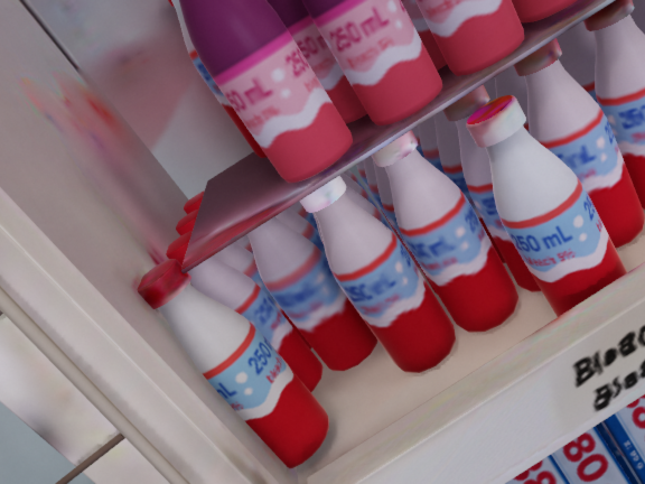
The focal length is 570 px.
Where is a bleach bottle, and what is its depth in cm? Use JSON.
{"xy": [578, 244], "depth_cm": 29.7}
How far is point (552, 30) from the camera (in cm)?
30.7
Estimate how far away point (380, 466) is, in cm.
27.4
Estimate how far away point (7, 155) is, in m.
0.254
